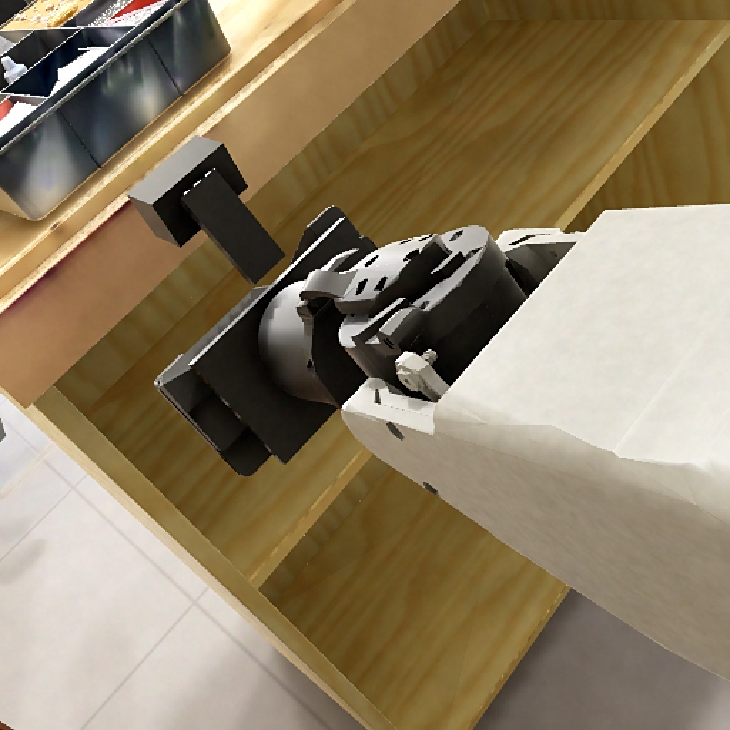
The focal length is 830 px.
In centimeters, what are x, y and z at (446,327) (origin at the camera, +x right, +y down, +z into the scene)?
(2.5, -1.1, 25.0)

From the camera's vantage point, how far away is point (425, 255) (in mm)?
259

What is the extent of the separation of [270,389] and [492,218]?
1.938ft

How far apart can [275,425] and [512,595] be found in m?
0.85

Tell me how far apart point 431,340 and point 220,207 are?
143mm

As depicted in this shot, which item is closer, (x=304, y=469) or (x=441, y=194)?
(x=304, y=469)

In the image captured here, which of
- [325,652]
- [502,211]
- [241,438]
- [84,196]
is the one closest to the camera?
[241,438]

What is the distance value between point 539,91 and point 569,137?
126 mm

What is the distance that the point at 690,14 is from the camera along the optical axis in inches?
40.18

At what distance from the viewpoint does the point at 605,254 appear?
22.7 centimetres

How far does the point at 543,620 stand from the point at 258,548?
535mm

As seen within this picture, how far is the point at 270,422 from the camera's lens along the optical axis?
38.3cm

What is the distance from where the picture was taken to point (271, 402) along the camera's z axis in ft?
1.25

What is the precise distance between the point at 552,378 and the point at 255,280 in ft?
0.63

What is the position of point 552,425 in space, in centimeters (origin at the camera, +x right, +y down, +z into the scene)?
(4.2, 1.4, 18.7)

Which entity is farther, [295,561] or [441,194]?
[295,561]

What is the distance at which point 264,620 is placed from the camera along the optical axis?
69.7 cm

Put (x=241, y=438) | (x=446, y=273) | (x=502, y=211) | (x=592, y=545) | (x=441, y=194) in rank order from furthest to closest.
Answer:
1. (x=441, y=194)
2. (x=502, y=211)
3. (x=241, y=438)
4. (x=446, y=273)
5. (x=592, y=545)

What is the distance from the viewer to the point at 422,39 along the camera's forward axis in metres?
1.17

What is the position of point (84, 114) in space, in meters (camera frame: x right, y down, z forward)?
(-0.163, -0.146, 0.480)

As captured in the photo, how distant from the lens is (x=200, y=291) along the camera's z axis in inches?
41.08

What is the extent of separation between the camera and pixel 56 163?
0.48 m
